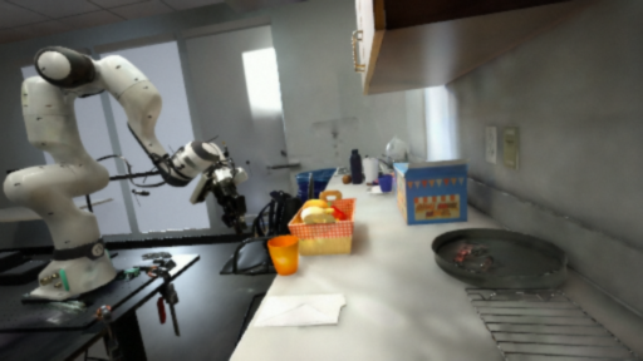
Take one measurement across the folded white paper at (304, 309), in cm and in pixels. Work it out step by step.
Physical span ≈ 15.7 cm
Endpoints: (261, 311), (341, 309)
Span in pixels = √((341 − 261)² + (311 − 309)²) = 80 px
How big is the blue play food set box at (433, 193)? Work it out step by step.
Physical span ≈ 20.3 cm
Endpoints: (431, 161), (436, 222)
Span in pixels = √((436 − 431)² + (222 − 161)²) = 61 px
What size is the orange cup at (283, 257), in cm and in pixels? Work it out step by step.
Physical span ≈ 10.1 cm
Endpoints: (283, 235), (283, 275)
Span in pixels = 275 − 235 = 40 px
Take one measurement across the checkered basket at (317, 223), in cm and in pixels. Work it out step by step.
Physical span ≈ 18.3 cm
Endpoints: (288, 223), (353, 223)
Span in pixels = 353 − 288 = 65 px
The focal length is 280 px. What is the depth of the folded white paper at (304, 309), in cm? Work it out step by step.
Depth = focal length × physical span / span in pixels = 280 × 15.7 / 80 = 55.0 cm
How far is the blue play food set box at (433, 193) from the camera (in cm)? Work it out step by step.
Depth = focal length × physical span / span in pixels = 280 × 20.3 / 61 = 93.2 cm
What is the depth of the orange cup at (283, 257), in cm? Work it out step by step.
Depth = focal length × physical span / span in pixels = 280 × 10.1 / 40 = 70.7 cm
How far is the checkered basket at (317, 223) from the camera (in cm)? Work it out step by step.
Depth = focal length × physical span / span in pixels = 280 × 18.3 / 65 = 78.8 cm
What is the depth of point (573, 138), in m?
0.549
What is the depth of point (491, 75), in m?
0.848
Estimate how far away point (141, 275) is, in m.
0.999
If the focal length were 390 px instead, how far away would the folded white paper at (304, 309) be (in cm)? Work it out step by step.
Depth = focal length × physical span / span in pixels = 390 × 15.7 / 80 = 76.5 cm
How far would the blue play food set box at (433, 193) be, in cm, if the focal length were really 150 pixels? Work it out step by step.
Depth = focal length × physical span / span in pixels = 150 × 20.3 / 61 = 49.9 cm
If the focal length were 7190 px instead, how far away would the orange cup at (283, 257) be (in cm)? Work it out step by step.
Depth = focal length × physical span / span in pixels = 7190 × 10.1 / 40 = 1815.5 cm
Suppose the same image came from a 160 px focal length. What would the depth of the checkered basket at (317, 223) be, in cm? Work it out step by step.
Depth = focal length × physical span / span in pixels = 160 × 18.3 / 65 = 45.0 cm
